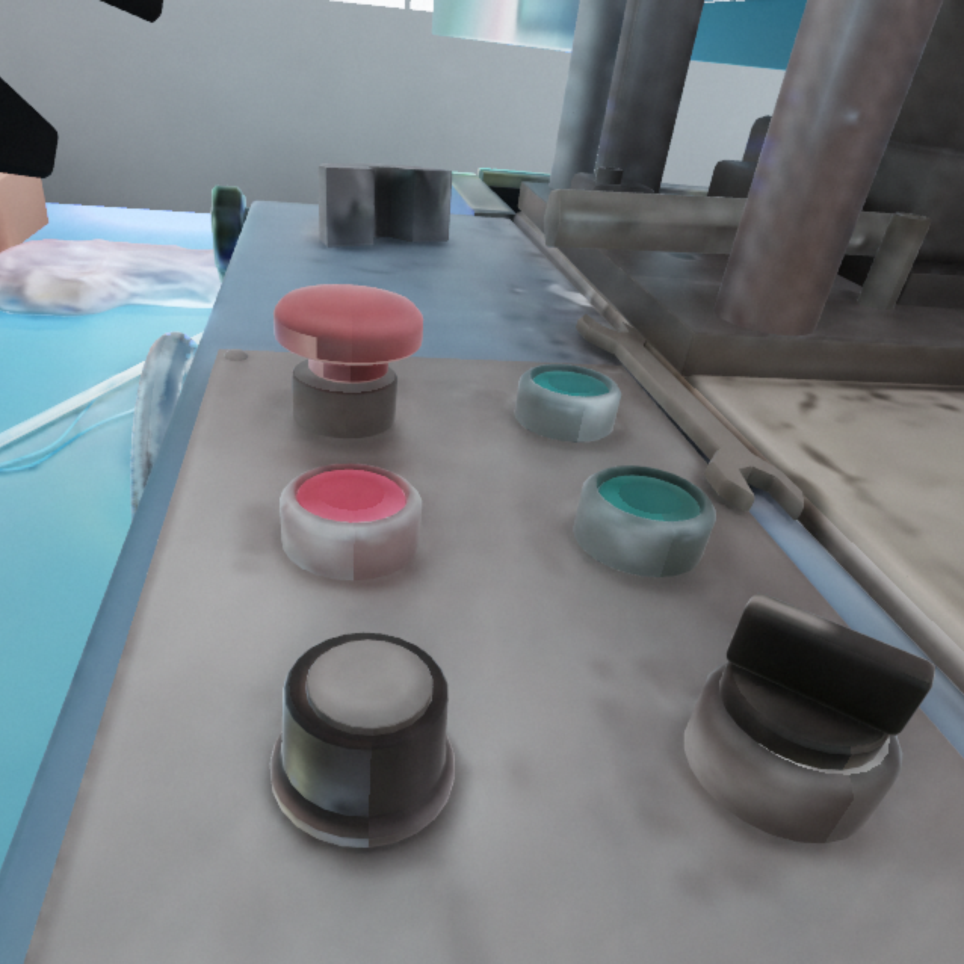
Which is further off, the black selector switch seen at (834, 673) or the small red button seen at (351, 487)? Answer in JSON. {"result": "small red button"}
Which is further off, the dark grey half-ring block or the red stop button seen at (325, 327)? Answer in JSON. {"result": "dark grey half-ring block"}
Which is further off, the grey wrench or the black dial? Answer in JSON. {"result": "grey wrench"}
Can u tell how long the red stop button seen at (325, 327) is
I need it in centimeters. No need to be exact. Answer in JSON. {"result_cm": 4}
Could you tell me the width of the black dial? I need it in centimeters. No need to be exact. Answer in JSON. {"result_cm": 3}
